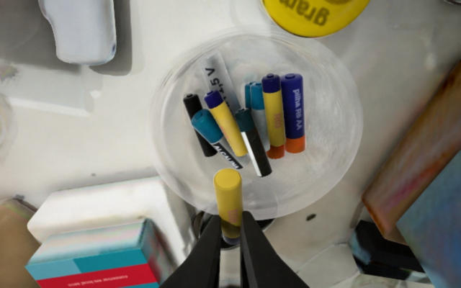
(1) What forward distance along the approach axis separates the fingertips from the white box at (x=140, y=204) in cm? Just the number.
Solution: 5.2
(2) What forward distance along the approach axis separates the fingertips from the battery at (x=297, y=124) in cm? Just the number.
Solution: 5.9
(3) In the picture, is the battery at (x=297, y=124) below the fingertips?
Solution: no
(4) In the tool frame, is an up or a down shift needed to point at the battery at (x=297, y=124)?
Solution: up
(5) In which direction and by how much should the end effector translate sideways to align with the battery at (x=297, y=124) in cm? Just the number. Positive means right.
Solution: 3.6
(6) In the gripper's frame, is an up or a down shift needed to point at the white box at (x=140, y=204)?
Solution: down
